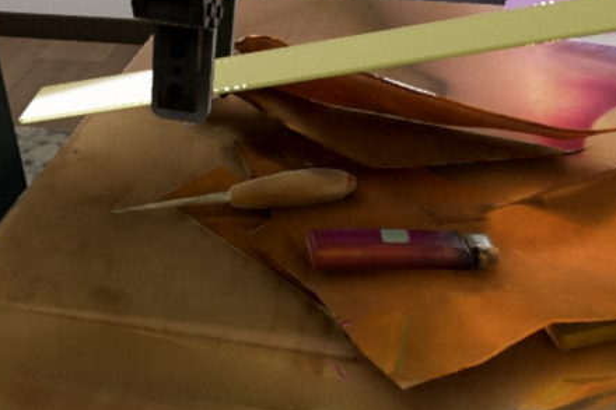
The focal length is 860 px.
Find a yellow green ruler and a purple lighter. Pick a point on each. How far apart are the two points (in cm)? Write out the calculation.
Yellow green ruler: pixel (408, 48), depth ~ 31.6 cm
Purple lighter: pixel (423, 249), depth ~ 36.4 cm
Gap across the image ~ 8.3 cm
Depth gap = 36.4 - 31.6 = 4.8 cm
Total distance = sqrt(gap across the image**2 + depth gap**2) = sqrt(8.3**2 + 4.8**2) = 9.6 cm
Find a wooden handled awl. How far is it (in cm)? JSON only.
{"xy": [287, 196], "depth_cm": 42.2}
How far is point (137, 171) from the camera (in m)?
0.47
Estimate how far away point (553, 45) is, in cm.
57.2
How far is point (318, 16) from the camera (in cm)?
62.7
